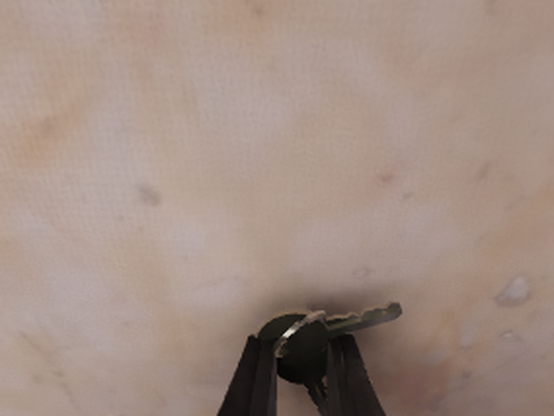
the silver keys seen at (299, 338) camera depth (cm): 8
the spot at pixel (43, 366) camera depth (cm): 10
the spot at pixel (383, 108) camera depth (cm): 8
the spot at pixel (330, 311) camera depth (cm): 9
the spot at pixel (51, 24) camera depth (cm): 8
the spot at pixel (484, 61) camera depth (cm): 7
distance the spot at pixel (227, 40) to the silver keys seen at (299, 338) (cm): 6
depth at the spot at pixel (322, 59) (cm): 8
